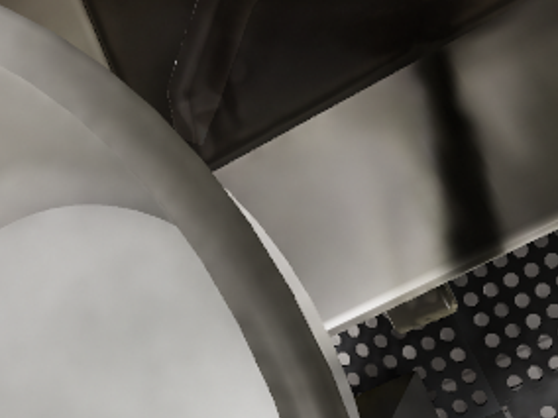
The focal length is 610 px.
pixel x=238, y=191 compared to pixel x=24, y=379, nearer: pixel x=24, y=379
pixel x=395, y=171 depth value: 0.20 m
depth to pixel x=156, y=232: 0.13 m
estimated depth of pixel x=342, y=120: 0.21 m
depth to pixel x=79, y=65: 0.06 m
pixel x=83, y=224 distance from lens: 0.13 m
